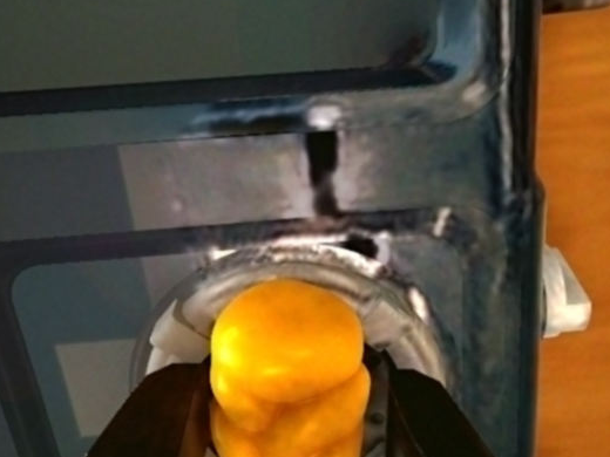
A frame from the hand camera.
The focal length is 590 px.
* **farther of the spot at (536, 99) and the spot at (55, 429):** the spot at (55, 429)
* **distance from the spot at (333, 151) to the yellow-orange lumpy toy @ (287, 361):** 5.0 centimeters
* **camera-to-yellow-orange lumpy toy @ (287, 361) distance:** 12.2 centimeters
